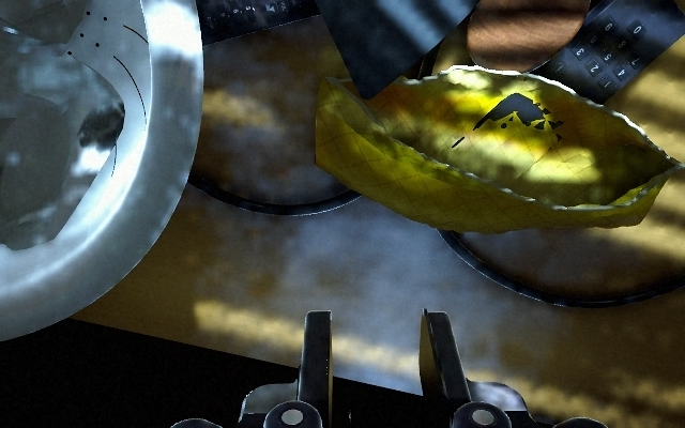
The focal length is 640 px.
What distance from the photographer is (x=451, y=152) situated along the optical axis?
38.4 centimetres

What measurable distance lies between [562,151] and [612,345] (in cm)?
18.3

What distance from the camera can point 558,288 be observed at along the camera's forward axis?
0.459m

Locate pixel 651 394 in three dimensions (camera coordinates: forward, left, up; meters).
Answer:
(0.507, -0.245, -0.143)

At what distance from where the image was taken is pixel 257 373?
1439 millimetres

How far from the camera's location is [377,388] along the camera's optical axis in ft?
2.571

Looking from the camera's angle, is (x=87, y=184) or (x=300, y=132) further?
(x=300, y=132)

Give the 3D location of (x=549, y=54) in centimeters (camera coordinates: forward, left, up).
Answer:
(35.0, -11.3, 8.8)

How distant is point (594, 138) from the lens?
1.237ft

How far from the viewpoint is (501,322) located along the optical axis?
0.471m

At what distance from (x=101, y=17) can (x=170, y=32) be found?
0.529 ft

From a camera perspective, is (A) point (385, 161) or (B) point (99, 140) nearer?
(B) point (99, 140)

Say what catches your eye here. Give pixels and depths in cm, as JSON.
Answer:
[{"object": "black cable", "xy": [599, 304], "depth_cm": 45.6}, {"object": "yellow bag", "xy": [408, 172], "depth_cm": 37.3}]

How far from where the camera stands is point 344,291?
456 mm

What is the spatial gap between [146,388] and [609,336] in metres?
1.206

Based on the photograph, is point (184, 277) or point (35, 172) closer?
point (35, 172)

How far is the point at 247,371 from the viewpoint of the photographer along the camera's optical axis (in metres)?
1.435

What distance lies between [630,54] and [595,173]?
71 mm
